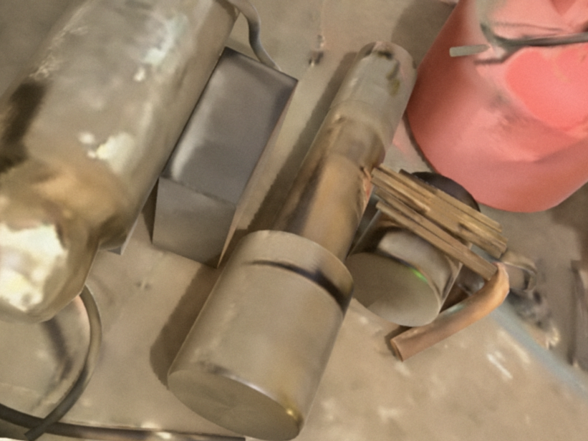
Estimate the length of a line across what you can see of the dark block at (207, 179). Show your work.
Physical size ≈ 26.0 cm
Opposite edges: (173, 253), (263, 63)
Apparent size = √((263 − 173)² + (253 − 63)²) = 210 px
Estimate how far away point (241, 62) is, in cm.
74.8
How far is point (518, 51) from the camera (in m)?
0.796
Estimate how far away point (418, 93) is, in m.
0.970
